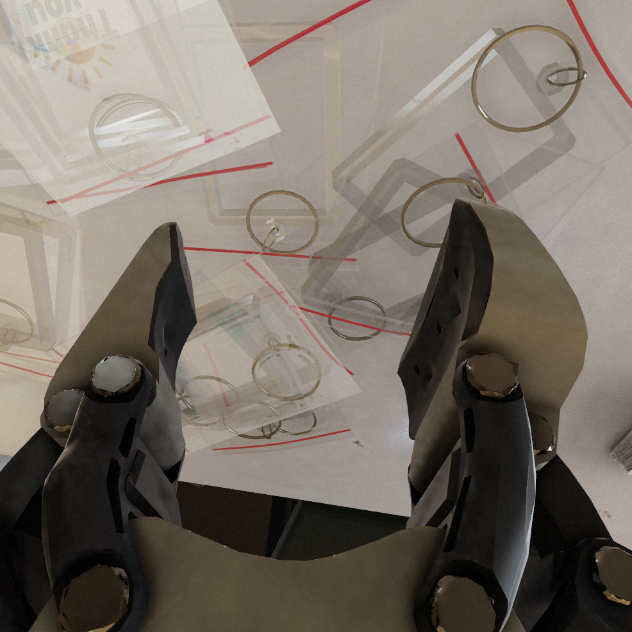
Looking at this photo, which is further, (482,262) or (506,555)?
(482,262)

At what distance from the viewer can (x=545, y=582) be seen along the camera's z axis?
7.9 centimetres

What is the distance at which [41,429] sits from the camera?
9.0 centimetres

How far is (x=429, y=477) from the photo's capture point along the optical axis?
0.332ft

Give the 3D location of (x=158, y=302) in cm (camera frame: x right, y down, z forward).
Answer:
(-3.1, -0.3, 10.1)

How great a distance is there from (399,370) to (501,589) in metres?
0.08

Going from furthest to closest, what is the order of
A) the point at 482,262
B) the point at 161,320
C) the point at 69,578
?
the point at 161,320, the point at 482,262, the point at 69,578

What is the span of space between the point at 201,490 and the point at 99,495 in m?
1.78

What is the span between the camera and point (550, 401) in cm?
8.9

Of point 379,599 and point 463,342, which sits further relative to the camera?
point 463,342

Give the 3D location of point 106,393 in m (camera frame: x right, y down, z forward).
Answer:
(-0.033, 0.012, 0.079)

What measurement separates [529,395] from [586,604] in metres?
0.03

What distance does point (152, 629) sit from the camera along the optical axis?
6.2cm

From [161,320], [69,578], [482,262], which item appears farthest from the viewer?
[161,320]

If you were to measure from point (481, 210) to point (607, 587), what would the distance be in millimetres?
61

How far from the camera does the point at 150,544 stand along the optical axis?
0.07 meters

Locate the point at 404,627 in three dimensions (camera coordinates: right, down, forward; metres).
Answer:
(0.011, 0.038, 0.063)

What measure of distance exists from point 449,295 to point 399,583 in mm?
56

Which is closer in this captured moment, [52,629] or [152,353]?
[52,629]

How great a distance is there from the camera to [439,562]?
64 mm

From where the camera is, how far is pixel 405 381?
0.13 metres

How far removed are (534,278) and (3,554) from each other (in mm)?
91

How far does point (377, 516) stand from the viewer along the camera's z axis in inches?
24.61
